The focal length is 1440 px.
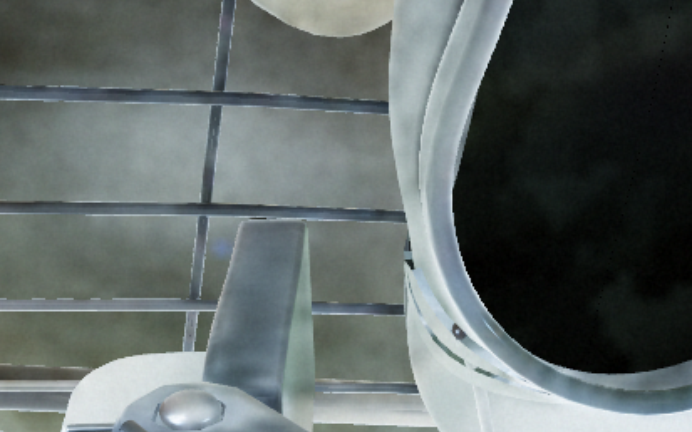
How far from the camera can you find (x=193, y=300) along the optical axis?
334mm

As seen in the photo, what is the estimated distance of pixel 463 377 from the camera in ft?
0.922

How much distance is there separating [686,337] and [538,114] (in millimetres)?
95

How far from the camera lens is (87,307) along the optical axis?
33.0 cm

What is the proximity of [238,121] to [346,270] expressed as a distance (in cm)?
7.6

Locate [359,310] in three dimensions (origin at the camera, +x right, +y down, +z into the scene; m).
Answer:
(0.003, 0.022, 0.339)

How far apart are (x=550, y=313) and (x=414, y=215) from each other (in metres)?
0.114

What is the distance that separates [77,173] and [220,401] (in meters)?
0.397

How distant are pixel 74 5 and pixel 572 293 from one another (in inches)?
11.64

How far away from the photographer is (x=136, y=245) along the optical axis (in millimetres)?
492

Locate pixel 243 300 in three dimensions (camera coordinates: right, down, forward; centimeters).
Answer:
(-1.0, 0.8, 14.1)

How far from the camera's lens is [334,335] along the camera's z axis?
0.475 m

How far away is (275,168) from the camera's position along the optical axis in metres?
0.528

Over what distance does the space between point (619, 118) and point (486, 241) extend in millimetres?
44

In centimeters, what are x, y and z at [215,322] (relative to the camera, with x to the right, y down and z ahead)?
(-1.2, 1.0, 13.7)

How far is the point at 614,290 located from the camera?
1.071ft

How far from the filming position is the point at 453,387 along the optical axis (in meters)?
0.303

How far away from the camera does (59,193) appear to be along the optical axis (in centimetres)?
49.7
